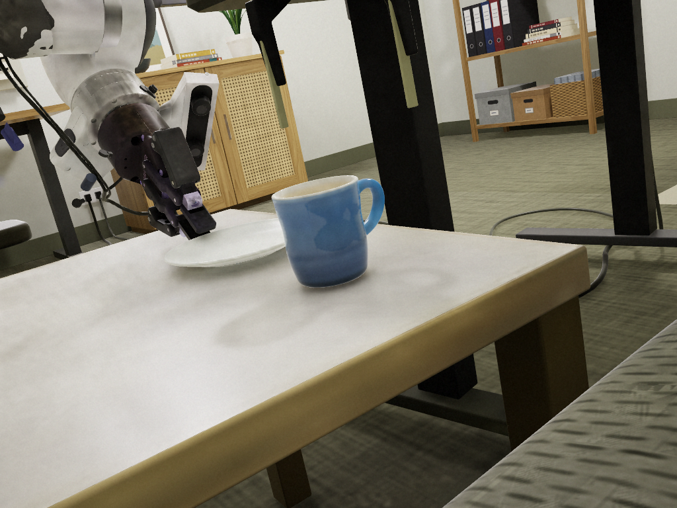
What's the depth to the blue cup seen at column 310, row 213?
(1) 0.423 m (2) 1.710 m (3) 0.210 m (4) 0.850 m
(1)

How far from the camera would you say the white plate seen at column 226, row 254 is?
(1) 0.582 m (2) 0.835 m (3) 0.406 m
(1)

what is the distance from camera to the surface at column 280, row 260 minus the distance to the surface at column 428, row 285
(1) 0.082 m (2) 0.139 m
(2)

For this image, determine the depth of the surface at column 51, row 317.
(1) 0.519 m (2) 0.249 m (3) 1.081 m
(1)

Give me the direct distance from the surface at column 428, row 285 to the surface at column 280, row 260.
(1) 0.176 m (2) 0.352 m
(1)

